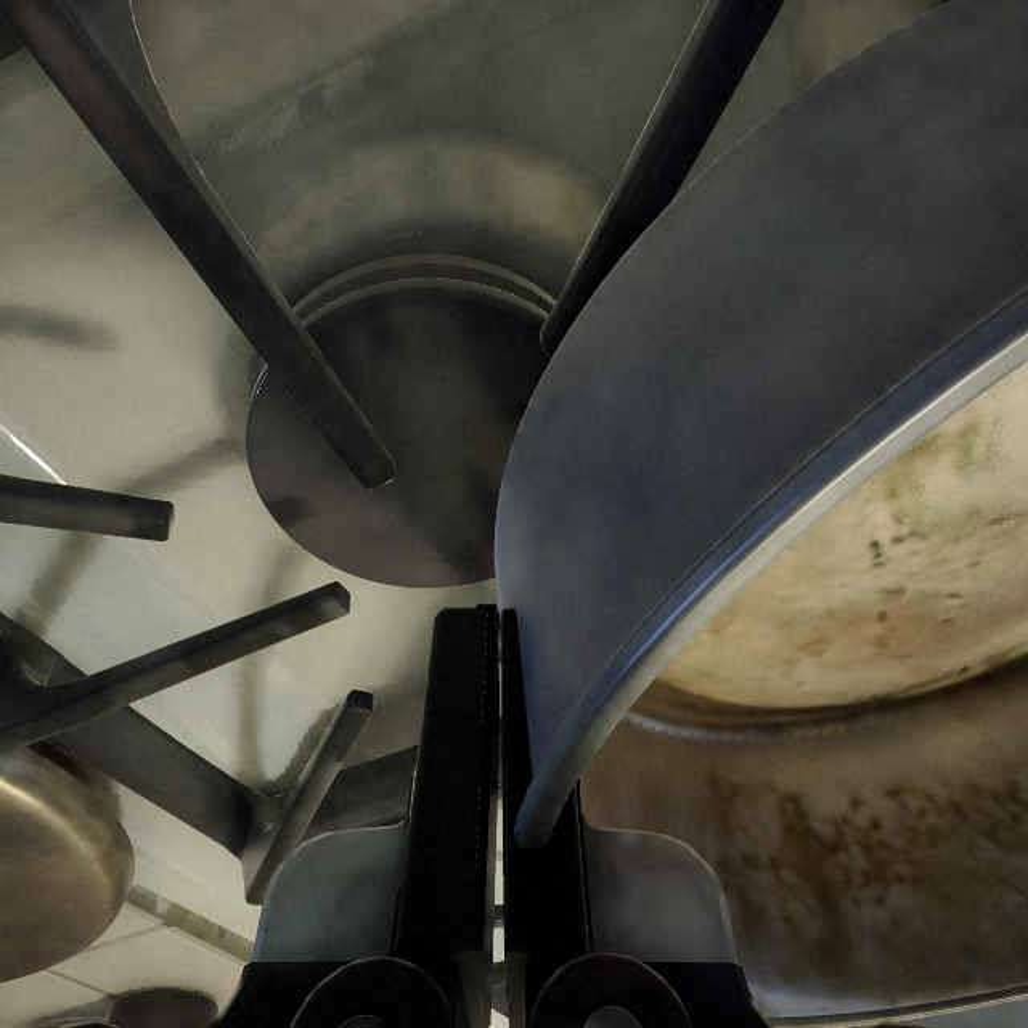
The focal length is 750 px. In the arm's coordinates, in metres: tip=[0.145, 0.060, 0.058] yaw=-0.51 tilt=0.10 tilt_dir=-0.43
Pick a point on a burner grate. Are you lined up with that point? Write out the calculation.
Burner grate: pixel (212, 795)
Where the gripper would land: (469, 363)
Offset right in the image ≈ -0.087 m
Offset up in the image ≈ -0.142 m
Image right, in the arm's axes = (cos(yaw), sin(yaw)) = (cos(-0.51), sin(-0.51)) = (0.873, -0.488)
Image up, in the arm's axes = (-sin(yaw), cos(yaw)) = (0.488, 0.873)
Move = offset right × image right + offset up × image up = -0.087 × (0.873, -0.488) + (-0.142) × (0.488, 0.873) = (-0.145, -0.082) m
Target = tip + move = (0.145, 0.060) + (-0.145, -0.082) = (0.000, -0.022) m
Distance to move = √((-0.145)² + (-0.082)²) = 0.167 m
Lined up (within 0.02 m)? 0.167 ≥ 0.02, so no
